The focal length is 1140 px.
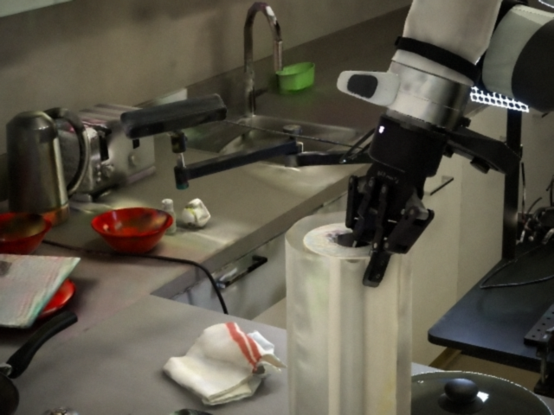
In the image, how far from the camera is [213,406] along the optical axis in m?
1.76

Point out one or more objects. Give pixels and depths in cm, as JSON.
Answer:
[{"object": "frying pan", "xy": [28, 349], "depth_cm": 180.8}, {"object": "red bowl", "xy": [138, 226], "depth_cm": 243.0}, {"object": "white cloth", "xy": [232, 361], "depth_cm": 182.8}, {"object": "kettle", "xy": [30, 164], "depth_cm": 243.9}]

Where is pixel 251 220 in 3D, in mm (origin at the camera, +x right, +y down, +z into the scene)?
(-57, 28, 2528)

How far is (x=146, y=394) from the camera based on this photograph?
70.84 inches

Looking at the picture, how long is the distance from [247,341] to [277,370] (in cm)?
6.9

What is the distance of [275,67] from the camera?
10.187 ft

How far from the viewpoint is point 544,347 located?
1.77 meters

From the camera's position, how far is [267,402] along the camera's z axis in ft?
5.81

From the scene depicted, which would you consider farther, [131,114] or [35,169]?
[35,169]

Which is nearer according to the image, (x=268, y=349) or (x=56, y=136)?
(x=268, y=349)

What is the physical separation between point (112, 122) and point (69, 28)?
11.31 inches

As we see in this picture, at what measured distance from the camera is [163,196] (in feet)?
8.80

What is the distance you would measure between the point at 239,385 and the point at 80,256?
66.8cm

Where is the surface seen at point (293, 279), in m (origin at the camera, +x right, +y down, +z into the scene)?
(0.017, 0.077, 1.217)

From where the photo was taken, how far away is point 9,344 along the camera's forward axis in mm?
1970

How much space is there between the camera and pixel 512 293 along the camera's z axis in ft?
6.72

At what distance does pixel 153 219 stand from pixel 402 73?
1354 mm

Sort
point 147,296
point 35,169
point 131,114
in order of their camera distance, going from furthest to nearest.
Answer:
point 35,169 → point 147,296 → point 131,114
